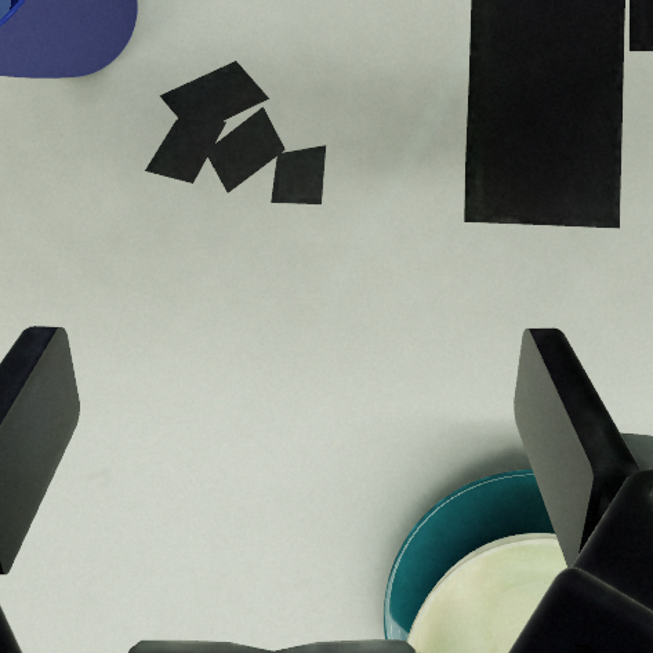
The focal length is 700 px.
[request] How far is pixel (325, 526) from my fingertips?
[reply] Pixel (325, 526) is 12.6 cm away.
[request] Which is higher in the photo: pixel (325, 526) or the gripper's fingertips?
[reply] In the photo, the gripper's fingertips appear higher than pixel (325, 526).
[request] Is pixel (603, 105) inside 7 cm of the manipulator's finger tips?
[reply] No
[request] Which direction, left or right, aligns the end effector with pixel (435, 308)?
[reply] right
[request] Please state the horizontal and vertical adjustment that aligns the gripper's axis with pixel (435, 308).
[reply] Go 4.3 cm right and 4.4 cm down.
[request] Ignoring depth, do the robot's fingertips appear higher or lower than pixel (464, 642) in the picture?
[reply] The robot's fingertips are higher in the picture.
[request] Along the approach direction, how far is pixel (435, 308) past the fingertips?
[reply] Approx. 8.1 cm.
